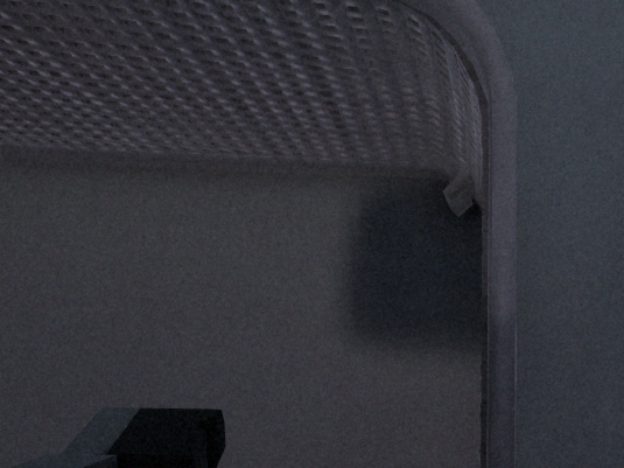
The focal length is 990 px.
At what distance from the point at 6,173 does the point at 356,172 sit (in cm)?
9.7

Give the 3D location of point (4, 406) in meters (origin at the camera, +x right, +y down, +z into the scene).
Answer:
(-0.081, 0.046, 0.275)

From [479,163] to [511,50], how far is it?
0.07 m

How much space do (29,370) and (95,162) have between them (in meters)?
0.06

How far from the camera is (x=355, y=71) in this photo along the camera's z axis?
0.19 m

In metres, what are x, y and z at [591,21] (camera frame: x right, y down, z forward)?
(0.072, -0.055, 0.250)

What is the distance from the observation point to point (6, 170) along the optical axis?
0.28 meters

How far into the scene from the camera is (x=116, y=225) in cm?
27.2

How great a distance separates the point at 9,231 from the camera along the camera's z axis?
27.9 centimetres

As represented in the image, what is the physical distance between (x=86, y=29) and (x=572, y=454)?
150 millimetres

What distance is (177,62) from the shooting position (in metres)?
0.20

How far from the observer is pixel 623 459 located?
0.783 feet

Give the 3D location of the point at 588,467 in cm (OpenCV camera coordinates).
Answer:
(6.8, 5.8, 24.1)

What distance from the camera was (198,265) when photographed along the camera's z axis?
0.27 m

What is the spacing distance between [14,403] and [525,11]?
170 mm

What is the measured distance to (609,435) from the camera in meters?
0.24

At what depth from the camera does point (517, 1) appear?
255mm
